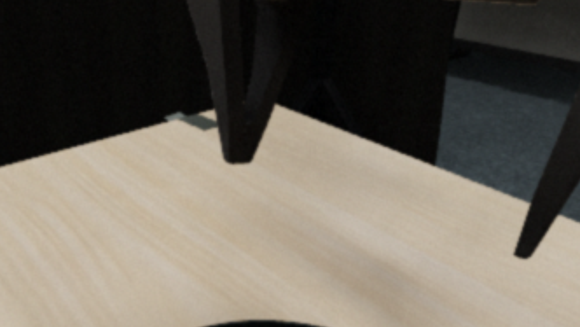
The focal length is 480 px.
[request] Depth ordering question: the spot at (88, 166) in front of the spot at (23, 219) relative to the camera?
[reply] No
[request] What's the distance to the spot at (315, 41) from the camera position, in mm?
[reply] The depth is 1584 millimetres.
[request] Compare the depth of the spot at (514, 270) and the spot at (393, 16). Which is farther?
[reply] Probably the spot at (393, 16).
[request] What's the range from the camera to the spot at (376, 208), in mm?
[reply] The camera is 327 millimetres from the spot at (376, 208).
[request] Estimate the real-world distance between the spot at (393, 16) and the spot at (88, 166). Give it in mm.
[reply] It comes to 1453 millimetres.
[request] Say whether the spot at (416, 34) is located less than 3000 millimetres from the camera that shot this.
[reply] Yes
